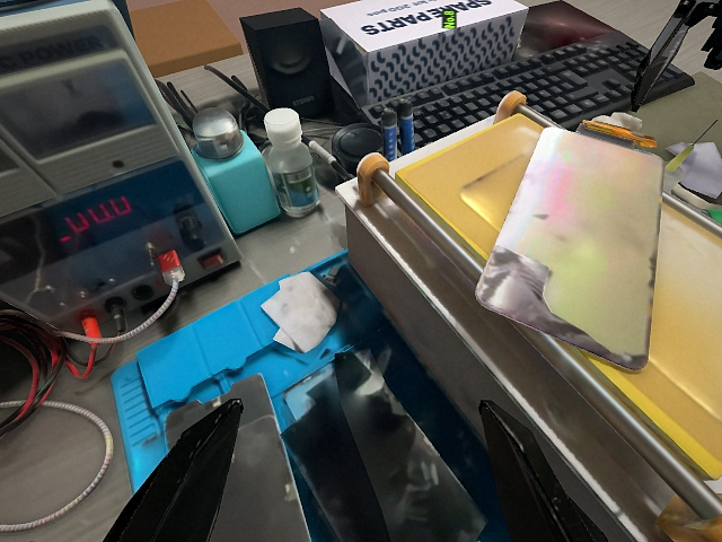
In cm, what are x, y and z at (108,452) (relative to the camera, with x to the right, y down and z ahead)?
(-17.3, 12.4, 22.7)

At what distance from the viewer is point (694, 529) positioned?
0.114 metres

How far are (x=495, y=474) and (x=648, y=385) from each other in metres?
0.085

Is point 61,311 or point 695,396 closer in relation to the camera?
point 695,396

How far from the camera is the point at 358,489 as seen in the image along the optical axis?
202 mm

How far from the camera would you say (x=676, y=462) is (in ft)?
0.393

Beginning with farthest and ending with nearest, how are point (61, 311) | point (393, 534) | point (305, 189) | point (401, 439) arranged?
point (305, 189) > point (61, 311) > point (401, 439) > point (393, 534)

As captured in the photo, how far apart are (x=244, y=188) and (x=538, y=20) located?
0.580 meters

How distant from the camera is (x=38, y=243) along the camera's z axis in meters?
0.202

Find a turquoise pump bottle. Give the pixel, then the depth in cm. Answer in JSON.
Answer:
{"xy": [240, 183], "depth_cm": 29.2}

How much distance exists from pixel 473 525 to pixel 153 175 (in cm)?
28.7

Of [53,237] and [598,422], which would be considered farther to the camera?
[53,237]

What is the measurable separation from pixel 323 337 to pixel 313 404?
5.5 cm

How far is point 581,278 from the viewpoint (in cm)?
15.9

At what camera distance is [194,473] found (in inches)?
3.17

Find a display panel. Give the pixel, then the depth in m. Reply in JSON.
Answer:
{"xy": [562, 244], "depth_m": 0.170}

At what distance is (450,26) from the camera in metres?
0.403

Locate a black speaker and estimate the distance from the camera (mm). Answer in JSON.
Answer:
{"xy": [289, 85], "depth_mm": 406}

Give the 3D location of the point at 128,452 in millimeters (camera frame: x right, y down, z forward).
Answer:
(-160, 124, 227)

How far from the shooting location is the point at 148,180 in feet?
0.696
